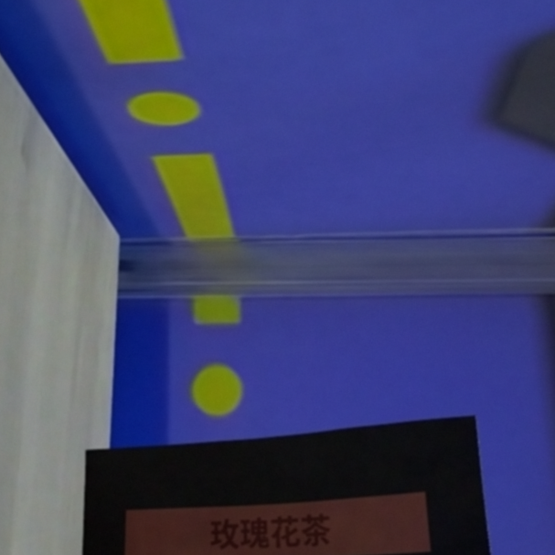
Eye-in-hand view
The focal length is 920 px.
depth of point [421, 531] 17.1 cm
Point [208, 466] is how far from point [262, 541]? 1.9 cm
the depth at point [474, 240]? 62.2 cm
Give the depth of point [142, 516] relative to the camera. 18.6 cm
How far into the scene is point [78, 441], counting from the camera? 49.3 cm
